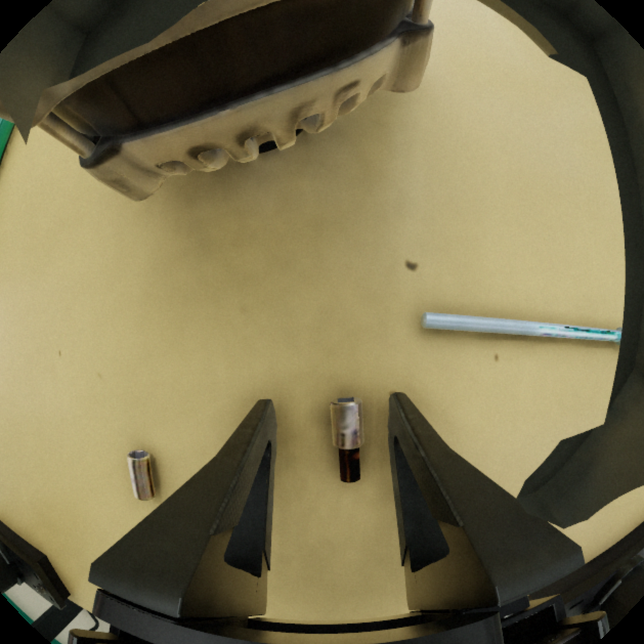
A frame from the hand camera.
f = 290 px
> How far away does the thin silver bar at pixel [589, 334] sit from the point where this was shot?
4.0 inches
> The silver bit socket at pixel [349, 423] or the spot at [488, 580], which one's closer?
the spot at [488, 580]
> Guess how far the spot at [373, 270] is from the lens.
4.6 inches
> Could you estimate how far the spot at [464, 188] is from the camera?
4.5 inches
> Where along the depth axis is the spot at [524, 230], counting from the camera?
4.4 inches
> I'm checking: the spot at [263, 218] further than 10 inches from the camera? Reply YES or NO.
NO
